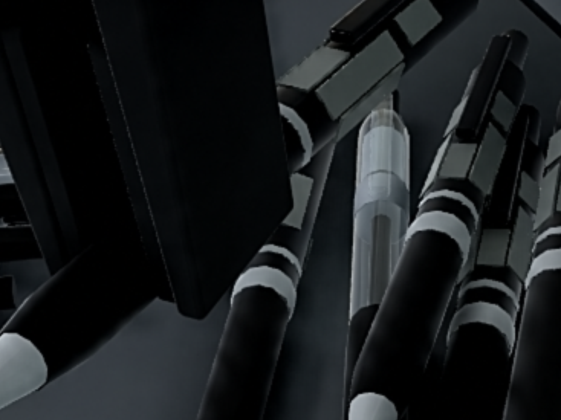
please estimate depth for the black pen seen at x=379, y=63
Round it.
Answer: 33 centimeters
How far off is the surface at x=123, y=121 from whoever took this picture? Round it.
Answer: 27 centimeters
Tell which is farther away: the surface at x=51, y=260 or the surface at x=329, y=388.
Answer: the surface at x=329, y=388
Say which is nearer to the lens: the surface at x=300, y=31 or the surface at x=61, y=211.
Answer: the surface at x=61, y=211
